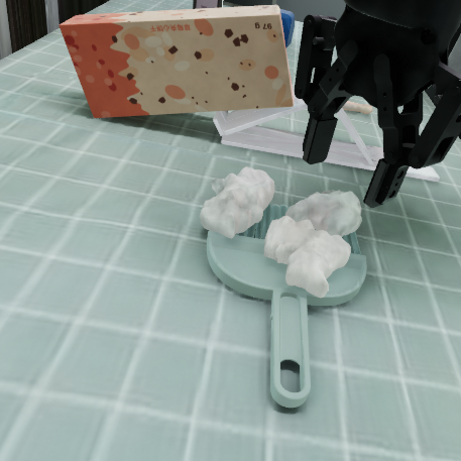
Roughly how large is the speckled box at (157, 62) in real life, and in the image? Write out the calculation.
Actual span ≈ 20.7 cm
Edges: (74, 67), (287, 55)
Span in pixels = √((287 − 74)² + (67 − 55)²) = 213 px
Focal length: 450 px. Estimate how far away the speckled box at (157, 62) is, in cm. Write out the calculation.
Distance = focal length × actual span / span in pixels = 450 × 20.7 / 213 = 43.7 cm
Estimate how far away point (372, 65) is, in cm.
29.2
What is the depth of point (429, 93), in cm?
90.4
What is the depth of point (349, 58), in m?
0.29
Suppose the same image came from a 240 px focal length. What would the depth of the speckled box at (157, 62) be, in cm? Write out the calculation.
Distance = focal length × actual span / span in pixels = 240 × 20.7 / 213 = 23.3 cm
